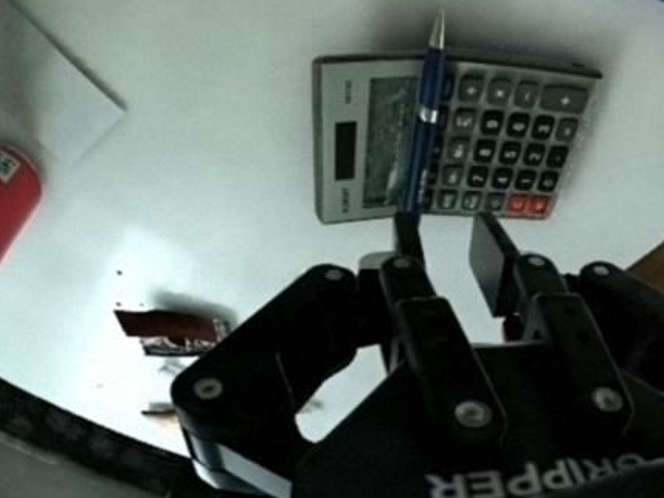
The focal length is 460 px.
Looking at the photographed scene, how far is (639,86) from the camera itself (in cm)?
19.8

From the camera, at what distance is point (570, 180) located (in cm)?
25.3

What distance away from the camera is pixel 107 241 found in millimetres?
350

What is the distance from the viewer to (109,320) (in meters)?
0.46

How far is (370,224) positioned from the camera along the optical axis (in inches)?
11.79

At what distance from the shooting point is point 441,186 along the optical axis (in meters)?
0.25

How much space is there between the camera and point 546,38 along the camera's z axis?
0.19m

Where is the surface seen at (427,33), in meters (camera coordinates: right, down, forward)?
(0.045, -0.101, 0.198)

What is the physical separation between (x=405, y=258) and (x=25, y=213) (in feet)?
0.96

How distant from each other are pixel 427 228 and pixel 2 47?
0.30 metres

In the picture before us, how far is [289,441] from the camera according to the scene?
0.08 metres

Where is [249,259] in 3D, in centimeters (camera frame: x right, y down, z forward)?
(-6.2, 0.9, 34.3)

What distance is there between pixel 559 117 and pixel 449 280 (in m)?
0.16

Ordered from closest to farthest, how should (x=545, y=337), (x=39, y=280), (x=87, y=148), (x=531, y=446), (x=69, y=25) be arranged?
(x=531, y=446) → (x=545, y=337) → (x=69, y=25) → (x=87, y=148) → (x=39, y=280)

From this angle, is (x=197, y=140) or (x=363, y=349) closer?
(x=197, y=140)

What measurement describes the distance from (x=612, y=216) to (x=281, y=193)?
220 mm

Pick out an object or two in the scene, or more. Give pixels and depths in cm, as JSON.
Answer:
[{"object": "crumpled wrapper", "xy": [172, 329], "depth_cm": 40.9}, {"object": "blue pen", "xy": [416, 168], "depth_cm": 22.6}]
